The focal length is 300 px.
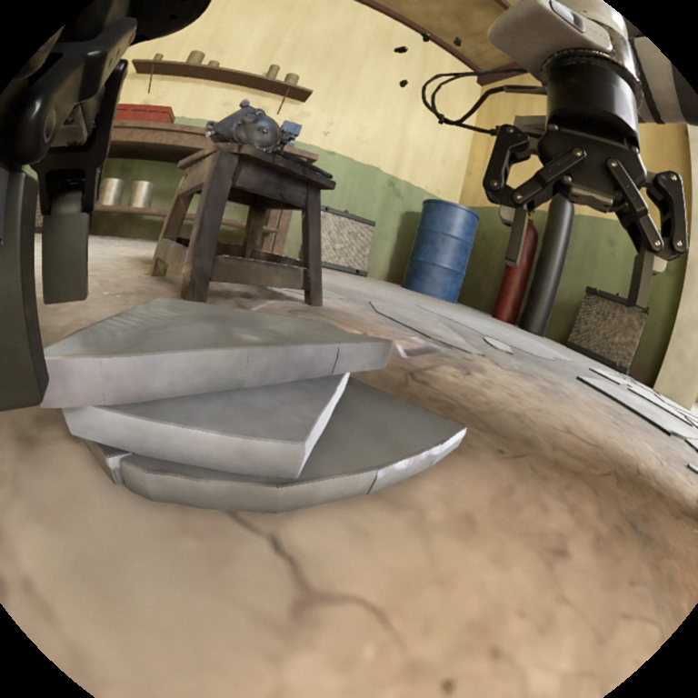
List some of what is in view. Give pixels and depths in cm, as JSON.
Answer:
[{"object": "grey slab", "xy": [388, 452], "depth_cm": 15.6}]

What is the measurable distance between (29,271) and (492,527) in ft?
0.67

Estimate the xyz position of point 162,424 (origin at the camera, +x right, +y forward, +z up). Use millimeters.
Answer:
(-73, 98, -30)

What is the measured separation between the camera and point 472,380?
0.40 metres

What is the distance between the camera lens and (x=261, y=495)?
11.1cm

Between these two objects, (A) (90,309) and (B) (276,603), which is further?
(A) (90,309)

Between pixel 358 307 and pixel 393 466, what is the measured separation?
0.65 meters

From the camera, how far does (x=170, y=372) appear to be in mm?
110

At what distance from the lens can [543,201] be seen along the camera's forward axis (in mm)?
161

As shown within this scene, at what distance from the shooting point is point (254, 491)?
109mm

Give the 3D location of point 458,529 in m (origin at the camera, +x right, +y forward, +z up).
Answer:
(0.058, 0.130, -0.095)

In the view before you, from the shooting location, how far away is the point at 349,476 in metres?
0.13

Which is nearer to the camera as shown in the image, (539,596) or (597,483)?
(539,596)

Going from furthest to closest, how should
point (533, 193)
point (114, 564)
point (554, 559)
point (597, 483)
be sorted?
1. point (597, 483)
2. point (533, 193)
3. point (554, 559)
4. point (114, 564)

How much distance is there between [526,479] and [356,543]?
0.491 ft

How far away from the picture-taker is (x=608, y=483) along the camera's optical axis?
0.18 meters

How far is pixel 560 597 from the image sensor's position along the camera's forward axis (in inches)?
3.22

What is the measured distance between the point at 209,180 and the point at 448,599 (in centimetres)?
53.6
